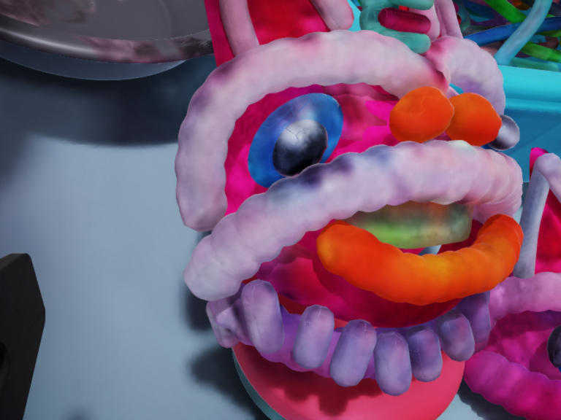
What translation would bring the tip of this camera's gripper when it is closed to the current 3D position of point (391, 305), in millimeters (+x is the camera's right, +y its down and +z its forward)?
(15, 9, 35)

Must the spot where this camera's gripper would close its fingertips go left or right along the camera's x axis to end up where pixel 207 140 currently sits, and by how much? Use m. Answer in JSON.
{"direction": "left", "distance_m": 0.025}

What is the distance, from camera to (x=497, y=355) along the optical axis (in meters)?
0.197

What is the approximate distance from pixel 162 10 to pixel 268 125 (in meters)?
0.164

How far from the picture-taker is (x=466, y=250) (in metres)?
0.143

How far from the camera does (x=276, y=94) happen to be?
0.150m

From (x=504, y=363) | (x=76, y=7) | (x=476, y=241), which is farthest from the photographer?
(x=76, y=7)

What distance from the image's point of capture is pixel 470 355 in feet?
0.514

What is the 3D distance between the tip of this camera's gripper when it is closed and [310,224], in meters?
0.025

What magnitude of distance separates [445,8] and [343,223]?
0.088 m

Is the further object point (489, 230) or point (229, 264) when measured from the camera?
point (489, 230)

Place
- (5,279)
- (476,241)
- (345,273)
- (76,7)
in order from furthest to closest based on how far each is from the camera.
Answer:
(76,7) → (476,241) → (345,273) → (5,279)

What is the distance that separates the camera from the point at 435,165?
12.9 cm

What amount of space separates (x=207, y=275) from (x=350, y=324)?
3.3 cm

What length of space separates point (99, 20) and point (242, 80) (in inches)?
5.66

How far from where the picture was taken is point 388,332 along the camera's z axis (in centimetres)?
14.3

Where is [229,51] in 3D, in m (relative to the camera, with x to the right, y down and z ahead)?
(-0.011, -0.035, 0.140)

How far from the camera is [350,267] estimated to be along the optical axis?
0.128 metres

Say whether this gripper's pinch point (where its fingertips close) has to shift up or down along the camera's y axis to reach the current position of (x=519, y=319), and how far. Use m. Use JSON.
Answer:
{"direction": "down", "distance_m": 0.023}

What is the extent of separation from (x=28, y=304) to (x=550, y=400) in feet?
0.489

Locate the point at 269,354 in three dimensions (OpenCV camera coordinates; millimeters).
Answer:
(-2, 32, 141)

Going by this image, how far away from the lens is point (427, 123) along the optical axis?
131 mm

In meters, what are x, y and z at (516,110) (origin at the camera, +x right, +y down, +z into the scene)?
(0.086, -0.036, 0.232)

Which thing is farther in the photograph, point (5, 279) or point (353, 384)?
point (353, 384)

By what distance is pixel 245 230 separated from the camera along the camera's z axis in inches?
5.04
